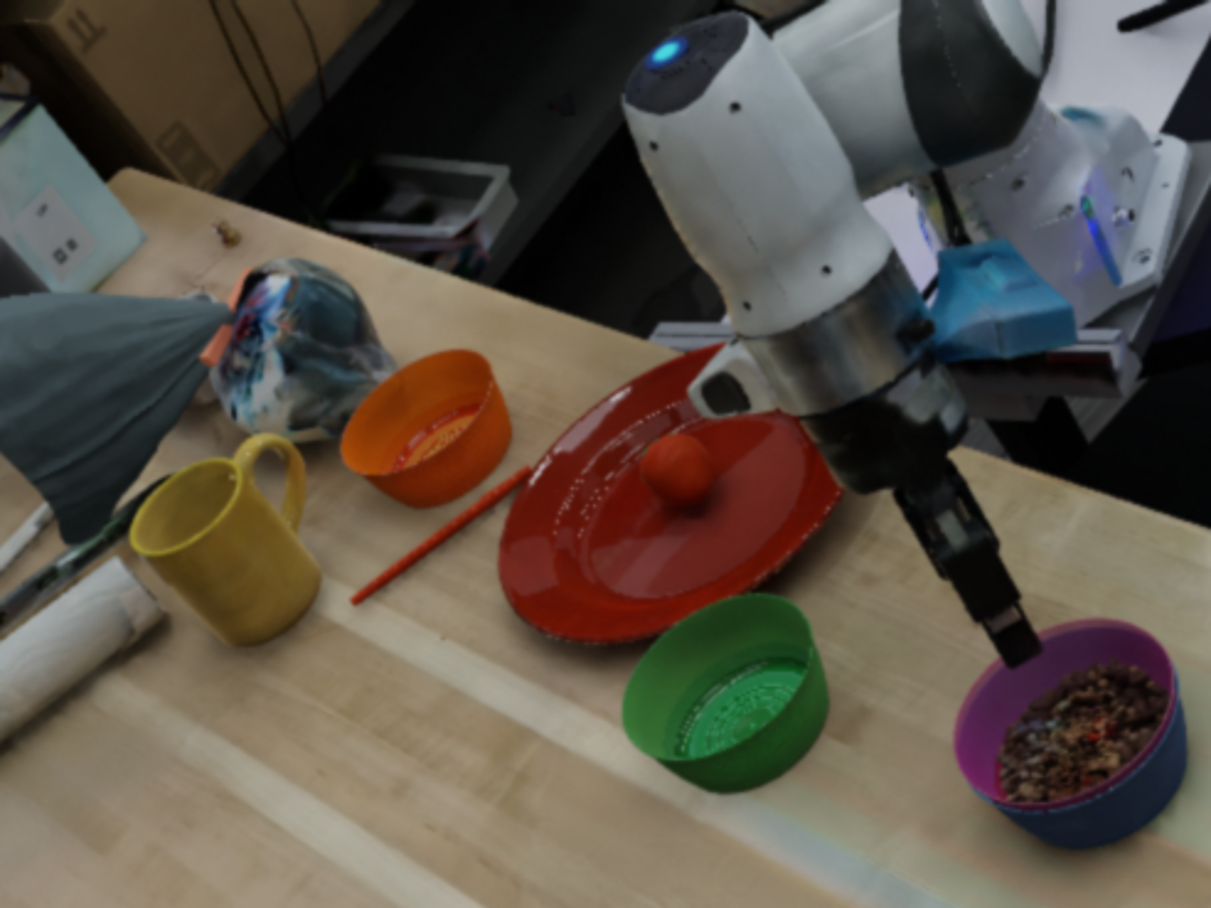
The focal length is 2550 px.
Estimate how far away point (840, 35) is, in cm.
122.7
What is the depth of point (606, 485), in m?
1.664
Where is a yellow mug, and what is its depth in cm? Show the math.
Pixel: (227, 549)
Edge pixels: (184, 467), (314, 602)
Size in pixels = sqrt((314 - 184)^2 + (602 - 467)^2) = 187 px
Real size: about 12.4 cm
Depth = focal length * real size / size in pixels = 2550 * 12.4 / 187 = 169.1 cm
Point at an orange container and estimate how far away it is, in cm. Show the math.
Pixel: (409, 417)
Edge pixels: (354, 470), (501, 397)
Size in pixels = sqrt((501 - 354)^2 + (470 - 397)^2) = 164 px
Real size: about 11.5 cm
Depth = focal length * real size / size in pixels = 2550 * 11.5 / 164 = 178.8 cm
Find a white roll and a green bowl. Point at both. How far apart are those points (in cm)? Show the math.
White roll: pixel (43, 668), depth: about 174.2 cm
Green bowl: pixel (756, 692), depth: about 146.7 cm
Gap in the image plane: about 50.7 cm
Depth gap = 174.2 - 146.7 = 27.5 cm
Distance = sqrt(gap in the image plane^2 + depth gap^2) = sqrt(50.7^2 + 27.5^2) = 57.7 cm
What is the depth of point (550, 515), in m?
1.645
